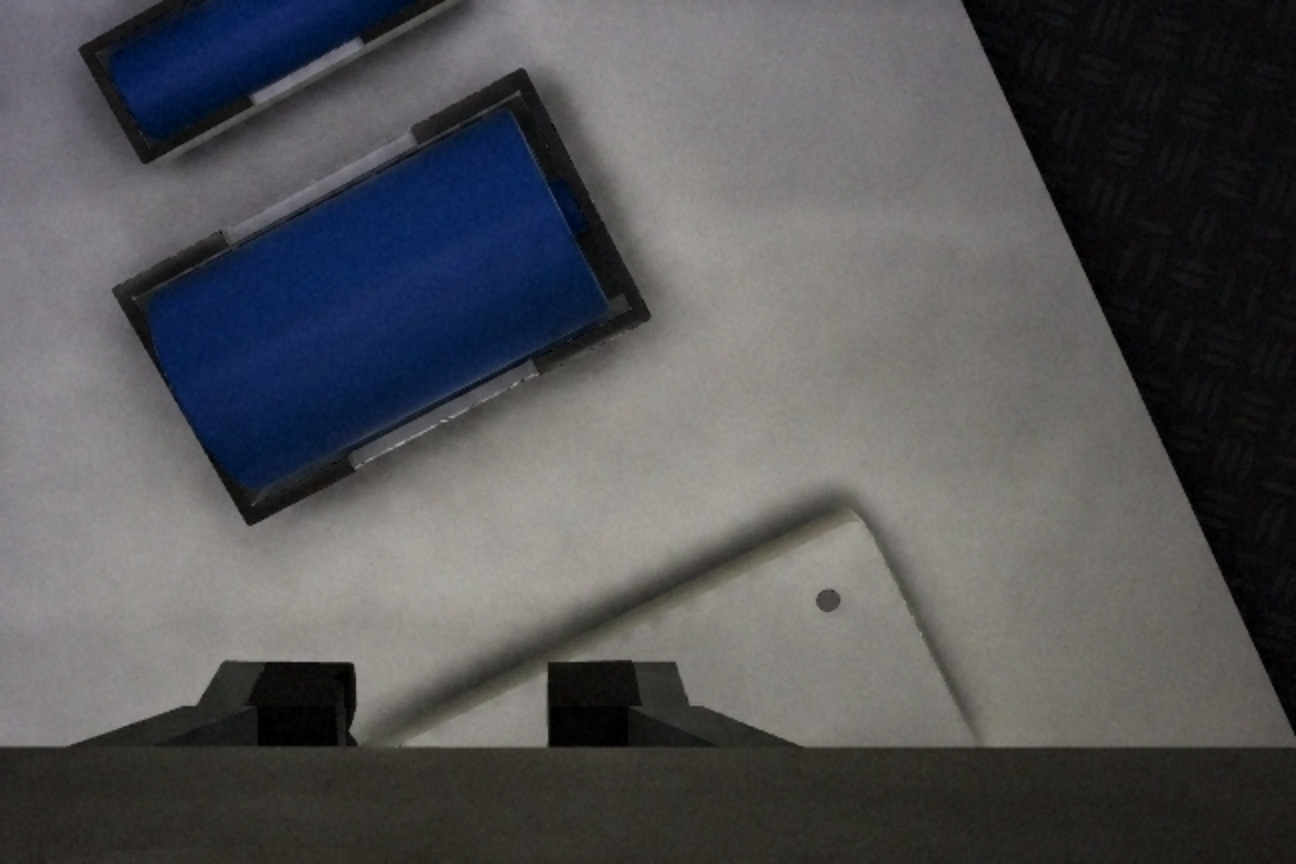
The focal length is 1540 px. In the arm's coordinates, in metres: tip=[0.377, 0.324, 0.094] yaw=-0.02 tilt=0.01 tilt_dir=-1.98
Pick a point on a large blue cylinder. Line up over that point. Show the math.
Large blue cylinder: at (405, 251)
Spot straight below the gripper: (475, 553)
Gap right in the picture ≈ -0.008 m
Gap up in the picture ≈ 0.051 m
Picture right, in the arm's axes = (cos(yaw), sin(yaw)) = (cos(-0.02), sin(-0.02)) = (1.000, -0.020)
Picture up, in the arm's axes = (-sin(yaw), cos(yaw)) = (0.020, 1.000)
Move = gap right · picture right + gap up · picture up = -0.008 · (1.000, -0.020) + 0.051 · (0.020, 1.000) = (-0.007, 0.051) m
Goal = tip + move = (0.377, 0.324) + (-0.007, 0.051) = (0.370, 0.375) m
Length of the move = √((-0.007)² + 0.051²) = 0.051 m
Lined up already (within 0.02 m)? 0.051 ≥ 0.02, so no
